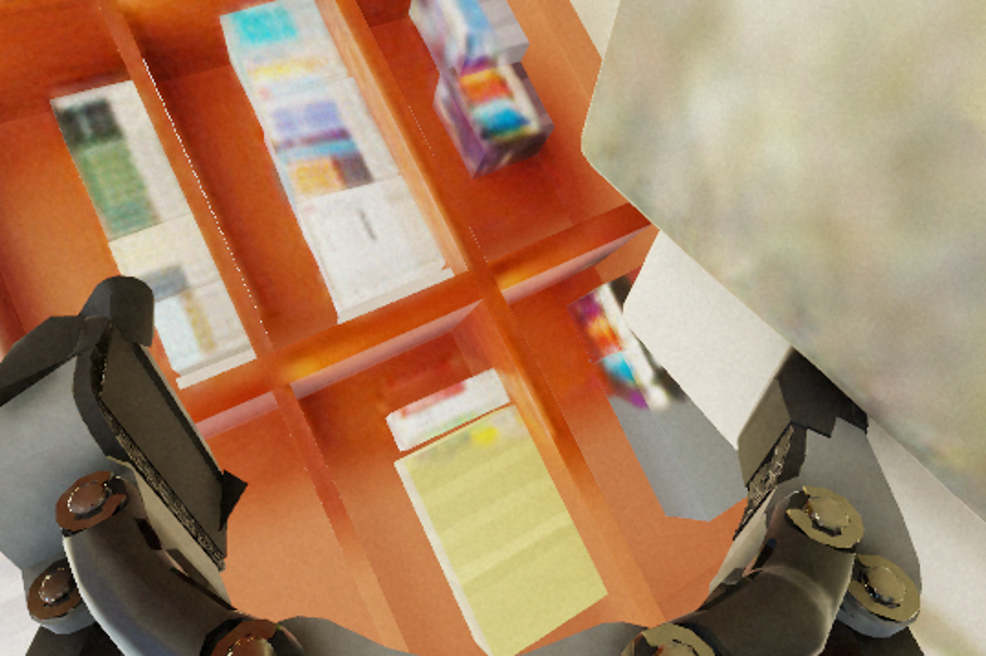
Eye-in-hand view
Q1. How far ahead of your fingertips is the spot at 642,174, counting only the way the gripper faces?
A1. about 0.4 in

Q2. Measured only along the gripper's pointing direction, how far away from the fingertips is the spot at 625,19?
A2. about 0.9 in

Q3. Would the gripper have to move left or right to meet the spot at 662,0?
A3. right

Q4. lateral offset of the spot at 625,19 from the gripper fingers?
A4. 1.1 in right

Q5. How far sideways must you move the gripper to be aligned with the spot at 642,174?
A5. 1.4 in right

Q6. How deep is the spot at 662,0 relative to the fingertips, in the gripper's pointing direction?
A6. about 0.6 in

